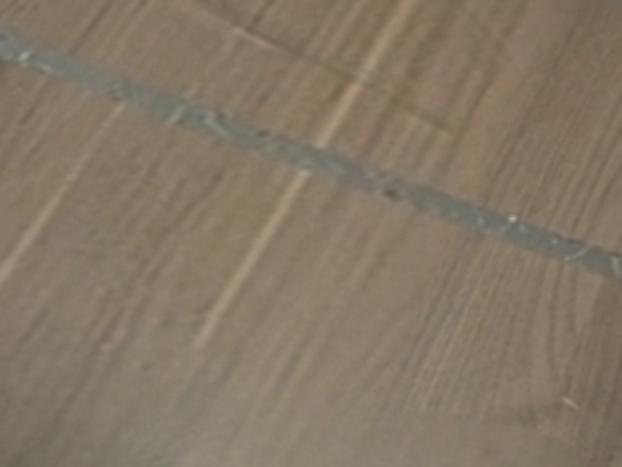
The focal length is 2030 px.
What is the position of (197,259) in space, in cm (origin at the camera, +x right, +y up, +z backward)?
(-5.8, -1.3, -104.3)

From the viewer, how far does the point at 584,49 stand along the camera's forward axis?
118.3 cm

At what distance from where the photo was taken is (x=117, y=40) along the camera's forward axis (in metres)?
1.15

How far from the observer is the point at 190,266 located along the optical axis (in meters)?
1.04

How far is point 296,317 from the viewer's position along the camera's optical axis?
1.02 meters

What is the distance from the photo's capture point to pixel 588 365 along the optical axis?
1016mm

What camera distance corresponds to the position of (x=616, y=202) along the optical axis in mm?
1098

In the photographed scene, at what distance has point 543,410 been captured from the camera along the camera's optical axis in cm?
99.3

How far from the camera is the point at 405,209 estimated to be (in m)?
1.08

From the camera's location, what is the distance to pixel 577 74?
1.17 metres
